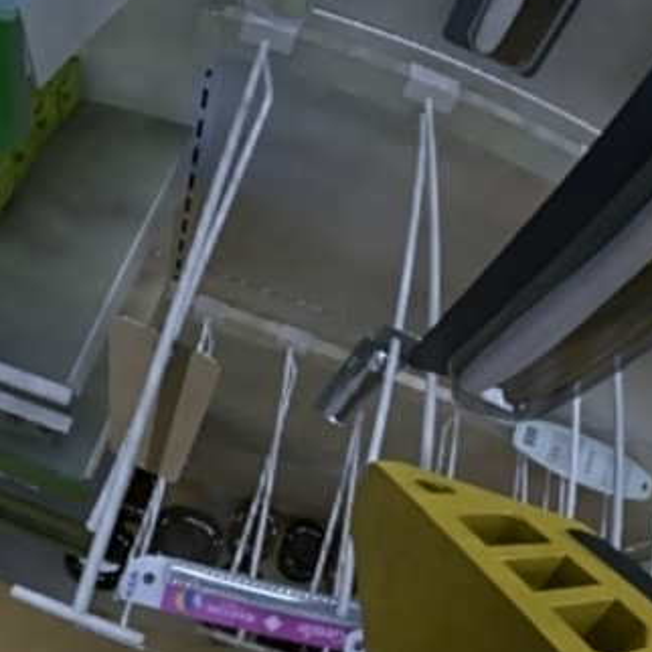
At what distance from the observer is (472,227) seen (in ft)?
1.545

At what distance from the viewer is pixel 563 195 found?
12.0cm

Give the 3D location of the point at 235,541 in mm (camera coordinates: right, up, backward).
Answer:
(-157, -397, -1065)

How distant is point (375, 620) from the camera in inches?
3.51

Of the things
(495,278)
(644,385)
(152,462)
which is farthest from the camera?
(644,385)

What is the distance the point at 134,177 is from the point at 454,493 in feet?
1.200

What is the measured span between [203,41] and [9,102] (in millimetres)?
247

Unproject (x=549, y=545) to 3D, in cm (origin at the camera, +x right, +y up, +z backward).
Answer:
(3.1, -2.7, -7.4)

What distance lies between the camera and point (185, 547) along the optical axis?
1018 millimetres

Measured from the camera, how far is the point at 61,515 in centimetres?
61.4

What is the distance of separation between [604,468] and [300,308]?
400 mm

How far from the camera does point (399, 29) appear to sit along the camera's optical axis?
1.140ft

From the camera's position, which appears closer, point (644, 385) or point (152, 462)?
point (152, 462)

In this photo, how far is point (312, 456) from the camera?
2.979 feet

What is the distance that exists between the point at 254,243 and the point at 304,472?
0.530m

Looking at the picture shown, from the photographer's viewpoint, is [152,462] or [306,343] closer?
[152,462]

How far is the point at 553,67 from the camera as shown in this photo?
0.344m
